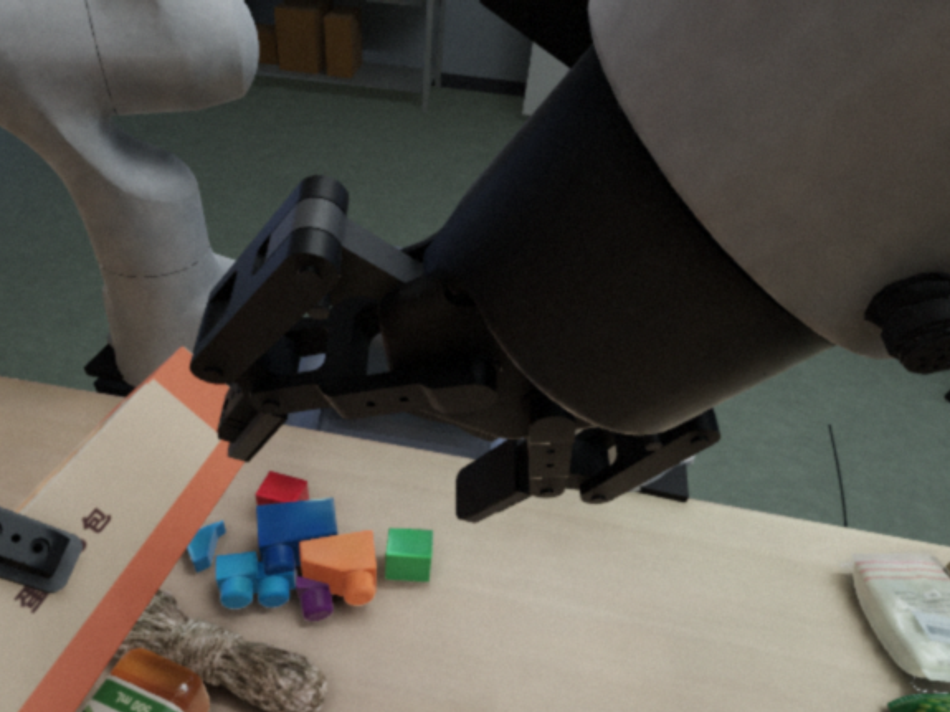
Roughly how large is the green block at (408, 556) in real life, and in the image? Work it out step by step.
Physical span ≈ 4.7 cm
Edge pixels: (407, 581), (410, 528)
Span in the image = √((410 - 407)² + (581 - 528)²) = 53 px
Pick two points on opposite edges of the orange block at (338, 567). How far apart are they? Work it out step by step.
Physical span ≈ 5.1 cm
Edge pixels: (335, 535), (341, 596)
Span in the image = √((341 - 335)² + (596 - 535)²) = 61 px
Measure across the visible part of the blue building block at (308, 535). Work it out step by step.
Physical span ≈ 6.5 cm
Edge pixels: (258, 541), (336, 532)
Span in the image = √((336 - 258)² + (541 - 532)²) = 79 px
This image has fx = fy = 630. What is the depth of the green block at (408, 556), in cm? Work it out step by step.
Distance from the camera = focal length × physical span / span in the image = 630 × 4.7 / 53 = 55.9 cm
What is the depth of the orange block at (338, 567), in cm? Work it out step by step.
Distance from the camera = focal length × physical span / span in the image = 630 × 5.1 / 61 = 52.7 cm
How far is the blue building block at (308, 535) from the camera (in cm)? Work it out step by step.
Distance from the camera = focal length × physical span / span in the image = 630 × 6.5 / 79 = 51.8 cm
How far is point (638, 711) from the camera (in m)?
0.48
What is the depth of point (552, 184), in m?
0.11
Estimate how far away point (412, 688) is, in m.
0.49
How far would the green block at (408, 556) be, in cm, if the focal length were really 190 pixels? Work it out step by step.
Distance from the camera = focal length × physical span / span in the image = 190 × 4.7 / 53 = 16.8 cm
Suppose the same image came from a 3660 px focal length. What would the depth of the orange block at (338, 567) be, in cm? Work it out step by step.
Distance from the camera = focal length × physical span / span in the image = 3660 × 5.1 / 61 = 306.0 cm
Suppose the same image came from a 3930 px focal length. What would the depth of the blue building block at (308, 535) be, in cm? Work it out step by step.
Distance from the camera = focal length × physical span / span in the image = 3930 × 6.5 / 79 = 323.4 cm
